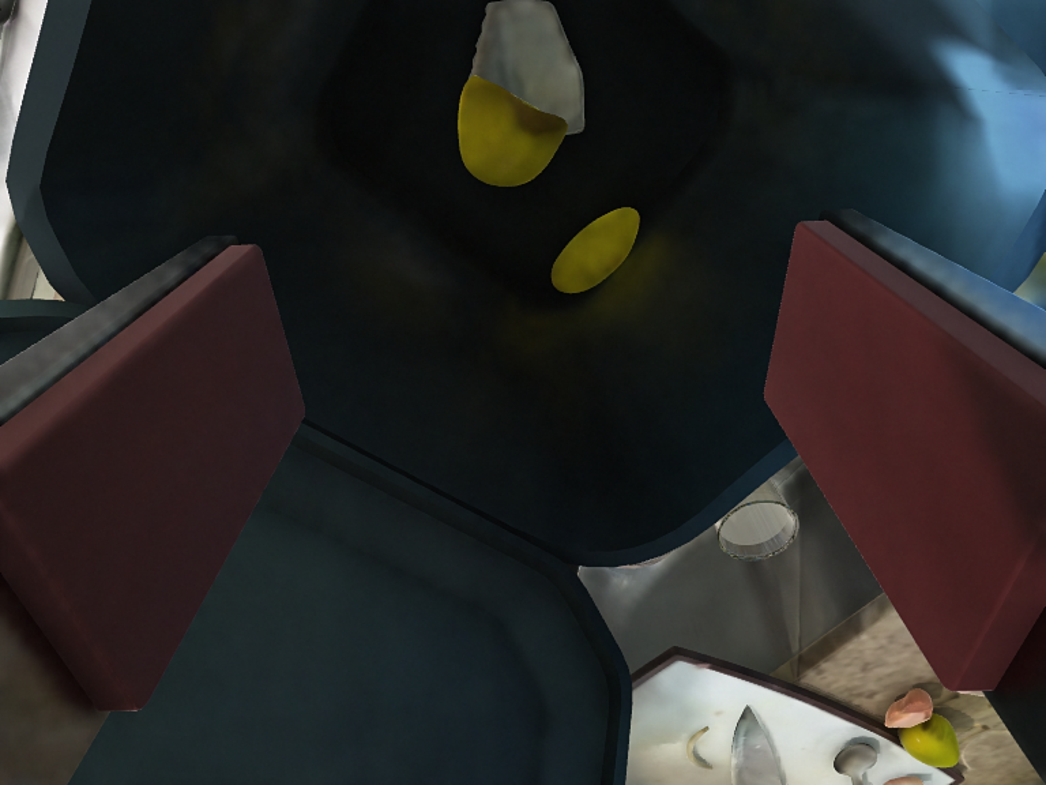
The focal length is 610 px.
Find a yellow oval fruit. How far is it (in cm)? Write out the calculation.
Location: (590, 247)
Opposite edges: (557, 290), (636, 211)
Size in the image = √((636 - 557)² + (290 - 211)²) = 112 px
Real size ≈ 5.4 cm
Distance = focal length × real size / size in the image = 610 × 5.4 / 112 = 29.4 cm
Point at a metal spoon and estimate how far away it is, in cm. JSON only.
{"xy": [858, 762], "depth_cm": 57.3}
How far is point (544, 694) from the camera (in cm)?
15.7
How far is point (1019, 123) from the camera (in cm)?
11.3
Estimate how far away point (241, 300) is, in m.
0.064
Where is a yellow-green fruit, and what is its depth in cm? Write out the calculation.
Location: (930, 750)
Opposite edges: (910, 754), (955, 733)
Size in the image = √((955 - 910)² + (754 - 733)²) = 50 px
Real size ≈ 4.4 cm
Distance = focal length × real size / size in the image = 610 × 4.4 / 50 = 53.7 cm
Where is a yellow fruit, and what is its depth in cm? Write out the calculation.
Location: (523, 145)
Opposite edges: (459, 117), (548, 163)
Size in the image = √((548 - 459)² + (163 - 117)²) = 100 px
Real size ≈ 4.2 cm
Distance = focal length × real size / size in the image = 610 × 4.2 / 100 = 25.6 cm
